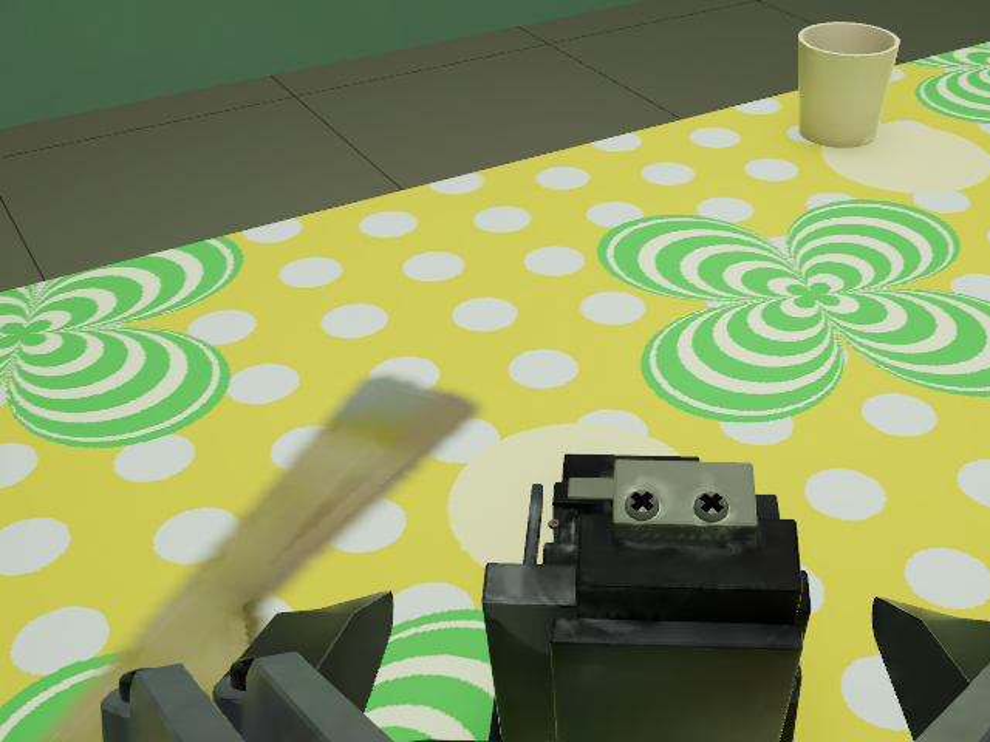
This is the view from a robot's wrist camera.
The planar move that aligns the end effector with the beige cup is 0.105 m right and 0.136 m up.
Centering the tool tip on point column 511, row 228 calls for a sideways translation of 0.049 m left.
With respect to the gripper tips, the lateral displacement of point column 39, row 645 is 0.164 m left.
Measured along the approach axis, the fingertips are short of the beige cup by 0.395 m.
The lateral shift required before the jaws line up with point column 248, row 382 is 0.137 m left.
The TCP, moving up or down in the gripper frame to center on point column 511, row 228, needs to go 0.066 m up.
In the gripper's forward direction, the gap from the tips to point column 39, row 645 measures 0.105 m.
